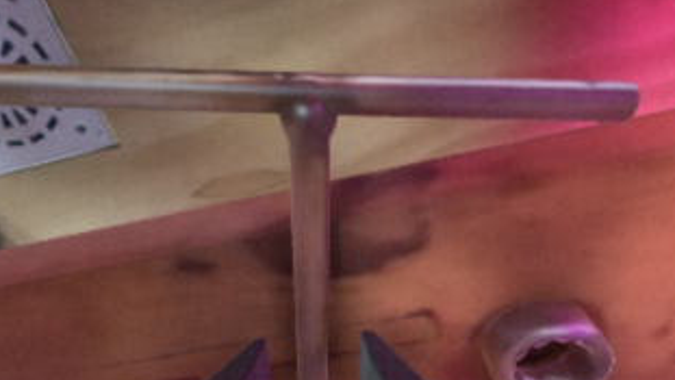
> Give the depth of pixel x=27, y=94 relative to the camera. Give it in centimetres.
7.1 centimetres
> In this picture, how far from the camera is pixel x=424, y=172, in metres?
0.103 metres
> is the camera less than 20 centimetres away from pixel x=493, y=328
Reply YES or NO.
YES
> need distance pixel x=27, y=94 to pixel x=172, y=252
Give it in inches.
1.7 inches
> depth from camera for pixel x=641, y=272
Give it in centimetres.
10.2 centimetres
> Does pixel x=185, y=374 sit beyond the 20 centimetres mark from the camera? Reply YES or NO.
NO
